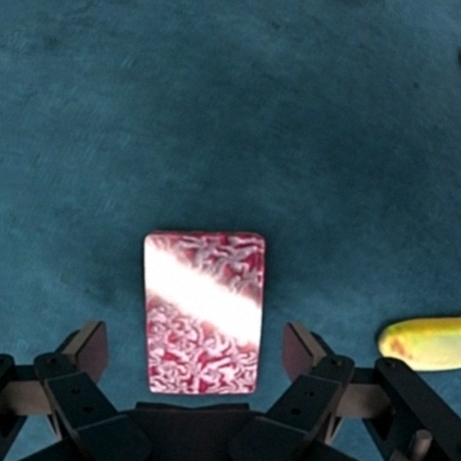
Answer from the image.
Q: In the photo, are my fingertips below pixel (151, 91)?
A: yes
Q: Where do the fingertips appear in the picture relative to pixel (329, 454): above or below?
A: above
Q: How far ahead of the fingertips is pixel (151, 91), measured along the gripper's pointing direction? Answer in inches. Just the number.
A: 1.3
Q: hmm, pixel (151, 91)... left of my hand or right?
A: left
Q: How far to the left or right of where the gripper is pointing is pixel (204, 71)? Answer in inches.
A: right 0.2
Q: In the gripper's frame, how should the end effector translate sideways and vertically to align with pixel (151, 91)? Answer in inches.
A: left 0.9, then up 4.8
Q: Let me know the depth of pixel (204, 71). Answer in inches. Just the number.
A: 6.6
